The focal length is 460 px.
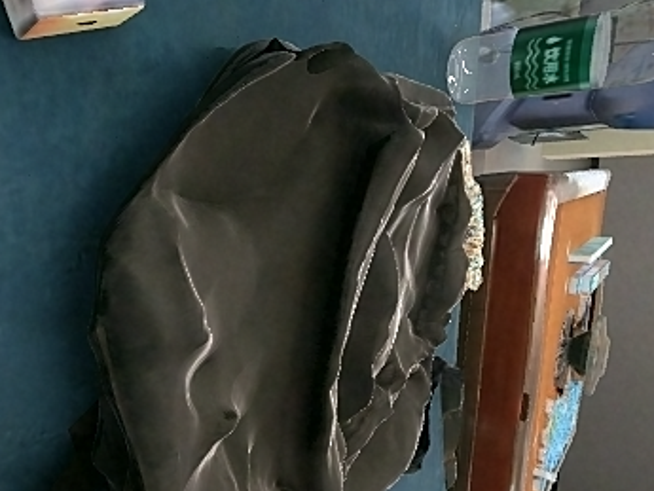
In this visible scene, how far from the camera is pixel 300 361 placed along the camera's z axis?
0.29 metres

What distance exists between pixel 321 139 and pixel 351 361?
0.594 feet

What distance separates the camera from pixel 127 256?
6.37 inches

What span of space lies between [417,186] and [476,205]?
19.3cm

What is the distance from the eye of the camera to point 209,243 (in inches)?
8.29

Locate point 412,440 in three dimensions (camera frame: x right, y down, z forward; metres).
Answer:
(0.074, 0.191, 0.478)

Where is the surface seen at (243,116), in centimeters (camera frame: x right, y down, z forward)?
(-4.0, -5.8, 21.2)

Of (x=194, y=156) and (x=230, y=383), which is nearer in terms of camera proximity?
(x=194, y=156)

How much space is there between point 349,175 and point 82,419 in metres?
0.19

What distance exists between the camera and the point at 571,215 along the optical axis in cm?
135.8

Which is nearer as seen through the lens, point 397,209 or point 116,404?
point 116,404

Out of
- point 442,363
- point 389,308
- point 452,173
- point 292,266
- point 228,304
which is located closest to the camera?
point 228,304

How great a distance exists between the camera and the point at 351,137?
0.855ft

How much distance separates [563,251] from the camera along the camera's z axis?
52.41 inches

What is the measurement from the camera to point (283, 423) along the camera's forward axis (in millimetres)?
292

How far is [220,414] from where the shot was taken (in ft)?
0.68

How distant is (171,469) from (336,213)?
161 millimetres
